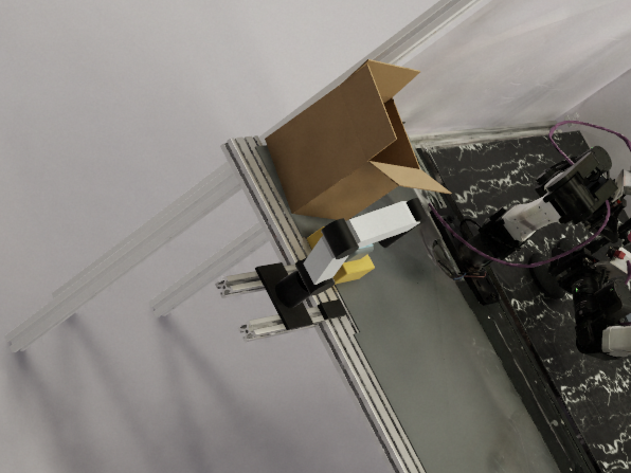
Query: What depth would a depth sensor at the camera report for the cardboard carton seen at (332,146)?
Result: 438 centimeters
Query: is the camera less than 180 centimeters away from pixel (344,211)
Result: no
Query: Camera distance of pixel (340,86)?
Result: 438 centimeters
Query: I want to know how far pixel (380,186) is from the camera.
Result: 445 centimeters
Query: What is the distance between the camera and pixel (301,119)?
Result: 443 centimeters
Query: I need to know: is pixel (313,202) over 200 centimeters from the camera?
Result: yes
